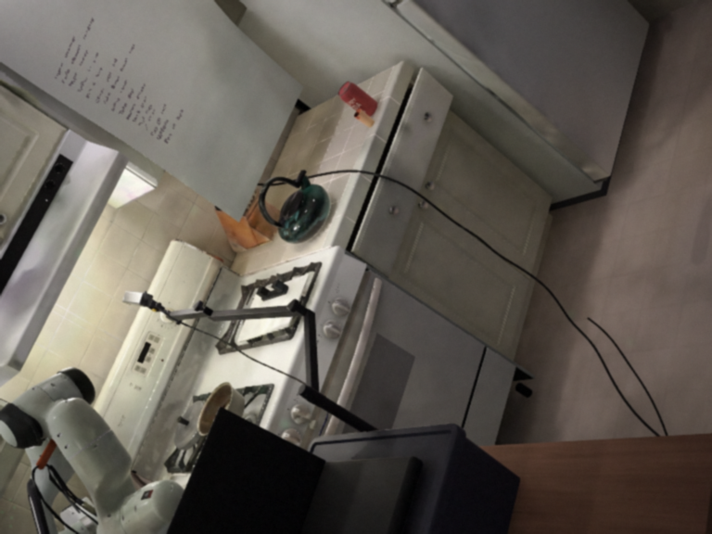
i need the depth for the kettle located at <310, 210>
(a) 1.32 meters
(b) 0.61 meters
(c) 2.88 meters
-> (c)
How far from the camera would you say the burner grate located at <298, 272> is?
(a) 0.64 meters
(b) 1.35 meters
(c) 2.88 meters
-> (c)
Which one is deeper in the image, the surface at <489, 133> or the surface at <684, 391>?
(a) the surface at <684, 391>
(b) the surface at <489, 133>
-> (b)
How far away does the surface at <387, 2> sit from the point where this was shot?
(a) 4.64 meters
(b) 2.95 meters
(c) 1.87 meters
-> (b)
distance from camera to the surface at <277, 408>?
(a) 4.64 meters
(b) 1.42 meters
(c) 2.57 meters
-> (c)
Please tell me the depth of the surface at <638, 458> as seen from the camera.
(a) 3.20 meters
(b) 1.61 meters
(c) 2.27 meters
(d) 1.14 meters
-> (b)
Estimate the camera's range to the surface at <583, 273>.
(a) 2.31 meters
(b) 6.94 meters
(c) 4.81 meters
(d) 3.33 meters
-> (d)
